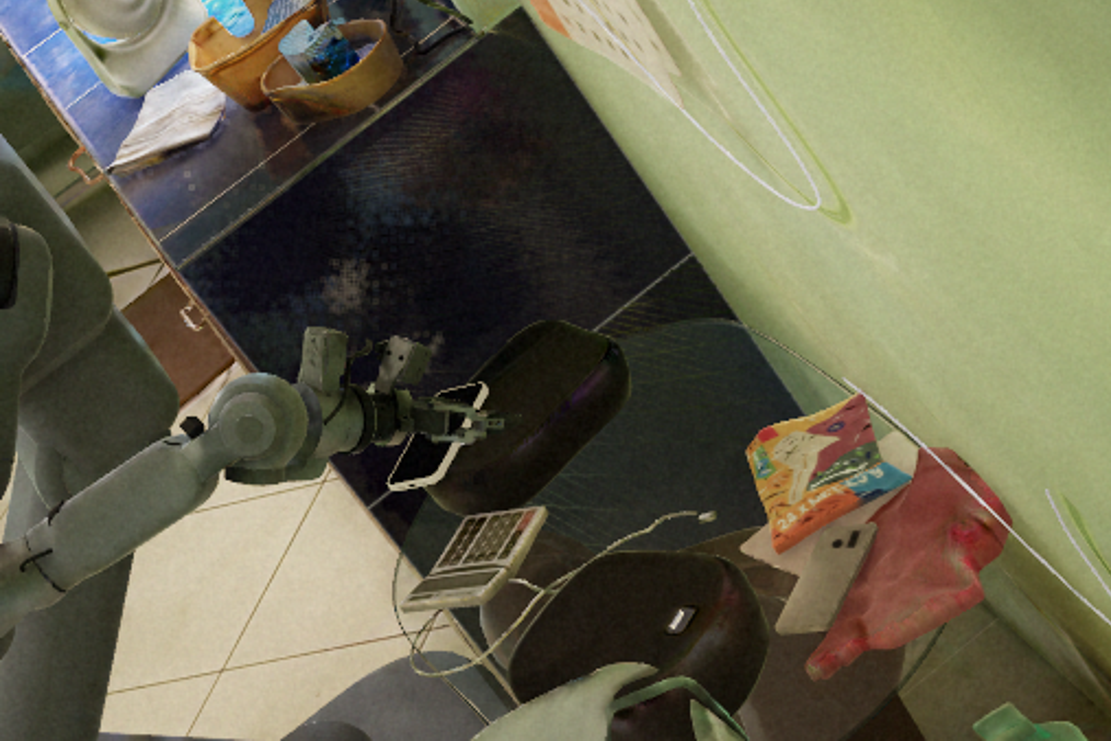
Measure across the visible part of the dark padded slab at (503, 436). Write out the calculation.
Actual span ≈ 27.9 cm
Opposite edges: (439, 504), (602, 334)
Span in pixels = √((602 − 439)² + (504 − 334)²) = 236 px
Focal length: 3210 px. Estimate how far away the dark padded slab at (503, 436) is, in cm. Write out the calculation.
Depth = focal length × actual span ÷ span in pixels = 3210 × 27.9 ÷ 236 = 379.5 cm
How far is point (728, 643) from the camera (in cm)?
322.5
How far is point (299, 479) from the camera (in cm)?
312.2
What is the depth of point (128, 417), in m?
3.427
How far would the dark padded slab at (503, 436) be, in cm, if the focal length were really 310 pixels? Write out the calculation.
Depth = focal length × actual span ÷ span in pixels = 310 × 27.9 ÷ 236 = 36.6 cm
